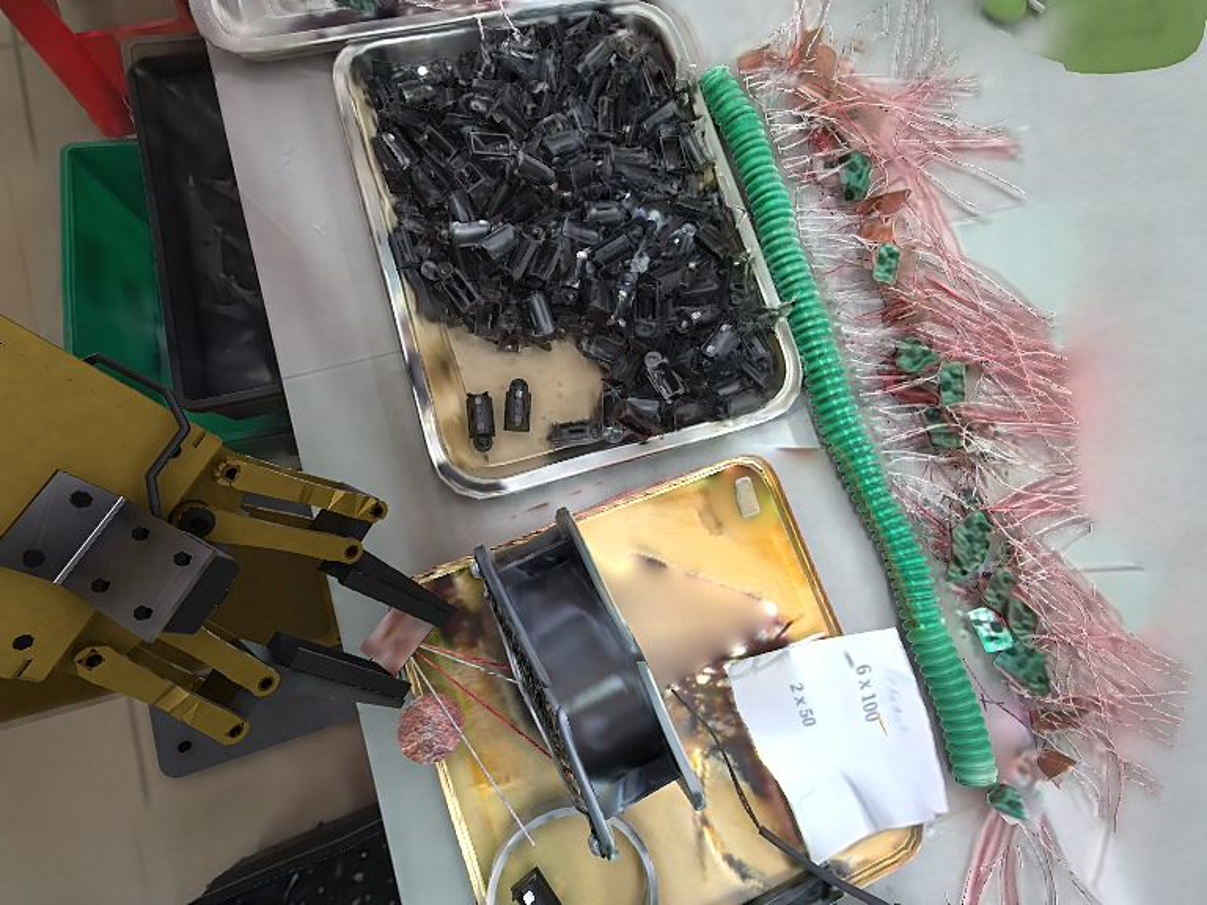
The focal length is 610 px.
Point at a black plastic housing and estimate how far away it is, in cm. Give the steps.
Pixel: (542, 278)
Endpoints: (533, 288), (556, 239)
Apparent size = sqrt((556 - 533)**2 + (288 - 239)**2) = 54 px
Actual size ~ 3.5 cm
Distance from the camera = focal length * actual size / apparent size = 610 * 3.5 / 54 = 39.5 cm
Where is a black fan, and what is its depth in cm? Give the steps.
Pixel: (597, 715)
Endpoints: (524, 542), (638, 801)
Apparent size = sqrt((638 - 524)**2 + (801 - 542)**2) = 283 px
Actual size ~ 10.8 cm
Distance from the camera = focal length * actual size / apparent size = 610 * 10.8 / 283 = 23.3 cm
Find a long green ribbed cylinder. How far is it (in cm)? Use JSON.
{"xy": [752, 146], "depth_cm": 46.1}
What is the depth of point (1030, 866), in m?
0.399
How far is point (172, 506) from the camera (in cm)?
18.8
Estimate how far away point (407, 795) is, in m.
0.366
